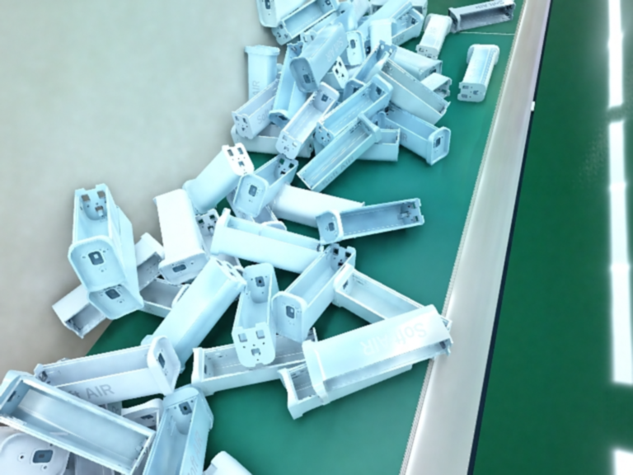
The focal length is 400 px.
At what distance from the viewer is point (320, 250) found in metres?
0.38

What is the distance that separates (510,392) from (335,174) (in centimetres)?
27.3

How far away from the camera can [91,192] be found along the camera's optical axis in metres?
0.35

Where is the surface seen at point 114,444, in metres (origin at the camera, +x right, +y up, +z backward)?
(-0.144, -0.147, -0.286)

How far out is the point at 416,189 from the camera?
456 millimetres

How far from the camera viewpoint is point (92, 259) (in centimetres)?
28.7

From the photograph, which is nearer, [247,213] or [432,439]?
[432,439]

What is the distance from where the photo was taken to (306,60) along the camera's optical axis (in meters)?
0.47

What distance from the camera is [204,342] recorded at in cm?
37.0

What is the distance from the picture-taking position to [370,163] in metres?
0.49

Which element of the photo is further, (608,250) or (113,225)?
(608,250)

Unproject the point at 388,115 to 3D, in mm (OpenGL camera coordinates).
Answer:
(95, 160, -529)

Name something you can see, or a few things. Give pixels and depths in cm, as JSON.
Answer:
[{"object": "handle housing", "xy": [272, 251], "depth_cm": 37.3}]

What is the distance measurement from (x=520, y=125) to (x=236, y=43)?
36.9 cm

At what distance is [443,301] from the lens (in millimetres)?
363

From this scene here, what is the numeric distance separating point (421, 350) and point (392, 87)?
0.31 meters

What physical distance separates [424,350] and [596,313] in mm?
161

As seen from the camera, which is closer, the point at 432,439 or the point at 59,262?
the point at 432,439
